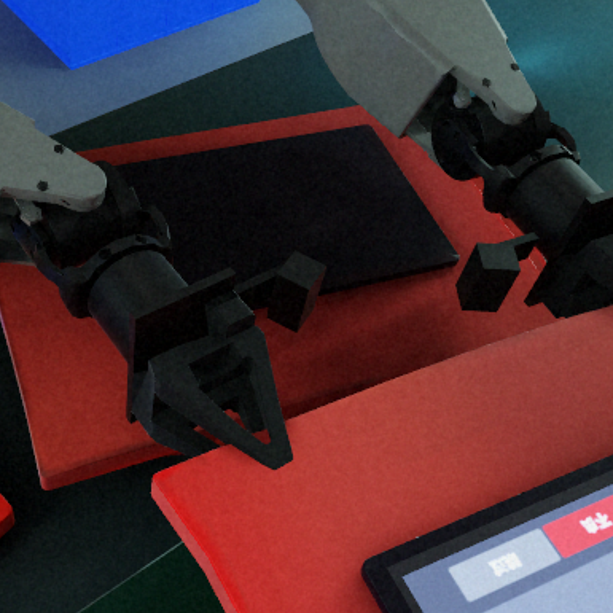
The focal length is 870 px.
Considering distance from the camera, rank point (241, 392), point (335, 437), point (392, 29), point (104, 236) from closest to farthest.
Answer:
point (335, 437), point (241, 392), point (104, 236), point (392, 29)

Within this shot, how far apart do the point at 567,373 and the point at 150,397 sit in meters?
0.24

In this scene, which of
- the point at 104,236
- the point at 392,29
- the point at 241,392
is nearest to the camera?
the point at 241,392

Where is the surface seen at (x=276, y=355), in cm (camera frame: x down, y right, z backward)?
(3.5, -2.2, -60.8)

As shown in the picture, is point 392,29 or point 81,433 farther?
point 392,29

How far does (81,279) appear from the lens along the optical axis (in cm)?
50.0

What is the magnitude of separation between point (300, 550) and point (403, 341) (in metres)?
0.24

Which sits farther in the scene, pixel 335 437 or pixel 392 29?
pixel 392 29

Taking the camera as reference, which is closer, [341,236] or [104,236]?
[104,236]

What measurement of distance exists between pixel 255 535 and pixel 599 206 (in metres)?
0.31

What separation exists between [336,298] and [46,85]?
1.62m

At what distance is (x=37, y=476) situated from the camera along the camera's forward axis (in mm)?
569

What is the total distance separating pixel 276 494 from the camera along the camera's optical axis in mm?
442

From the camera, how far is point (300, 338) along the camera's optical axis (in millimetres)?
621

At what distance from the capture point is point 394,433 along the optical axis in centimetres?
47.9

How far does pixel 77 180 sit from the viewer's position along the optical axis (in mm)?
514

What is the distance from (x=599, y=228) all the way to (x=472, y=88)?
0.14m

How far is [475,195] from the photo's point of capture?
2.464 feet

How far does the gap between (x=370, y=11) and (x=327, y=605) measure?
428mm

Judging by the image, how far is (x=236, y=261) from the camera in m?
0.64

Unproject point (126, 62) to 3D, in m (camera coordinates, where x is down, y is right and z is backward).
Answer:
(-0.609, -0.451, -2.150)

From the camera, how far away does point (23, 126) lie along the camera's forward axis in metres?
0.52

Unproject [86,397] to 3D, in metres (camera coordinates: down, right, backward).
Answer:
(0.060, -0.145, -0.558)
